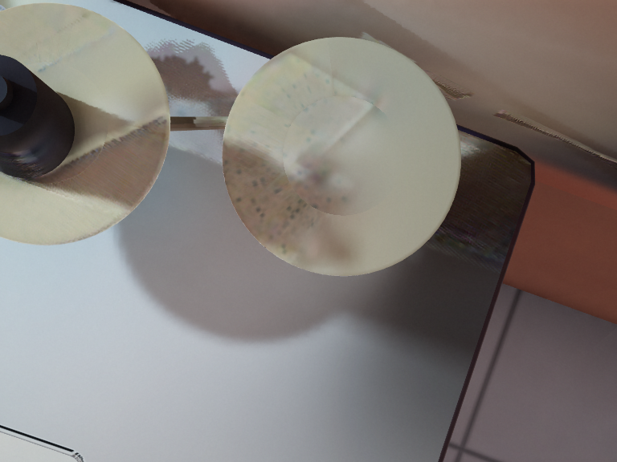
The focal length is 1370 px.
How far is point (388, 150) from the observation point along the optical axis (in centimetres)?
69.2

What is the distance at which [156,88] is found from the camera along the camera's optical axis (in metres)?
0.680

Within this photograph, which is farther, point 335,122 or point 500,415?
point 500,415

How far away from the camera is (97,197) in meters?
0.673

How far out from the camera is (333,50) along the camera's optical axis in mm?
693

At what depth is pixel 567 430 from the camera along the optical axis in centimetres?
154.3

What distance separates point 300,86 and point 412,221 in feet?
0.291

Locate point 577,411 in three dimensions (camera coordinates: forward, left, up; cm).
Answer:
(154.6, -30.3, -20.4)

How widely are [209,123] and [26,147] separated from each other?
0.372 ft

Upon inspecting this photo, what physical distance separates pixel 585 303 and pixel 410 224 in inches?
32.72

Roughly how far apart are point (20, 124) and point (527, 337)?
1053 mm

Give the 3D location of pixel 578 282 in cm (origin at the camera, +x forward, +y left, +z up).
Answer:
(134.9, -26.5, -5.1)

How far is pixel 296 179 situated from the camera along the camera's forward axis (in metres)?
0.686

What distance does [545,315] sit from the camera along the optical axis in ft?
5.090

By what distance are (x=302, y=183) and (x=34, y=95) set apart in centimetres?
16.0

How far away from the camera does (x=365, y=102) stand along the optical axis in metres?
0.693

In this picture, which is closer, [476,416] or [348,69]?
[348,69]

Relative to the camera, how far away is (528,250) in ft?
4.136

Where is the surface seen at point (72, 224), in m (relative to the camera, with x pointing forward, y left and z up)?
(0.671, 0.115, 0.003)

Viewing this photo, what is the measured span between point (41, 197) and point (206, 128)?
9.0 cm
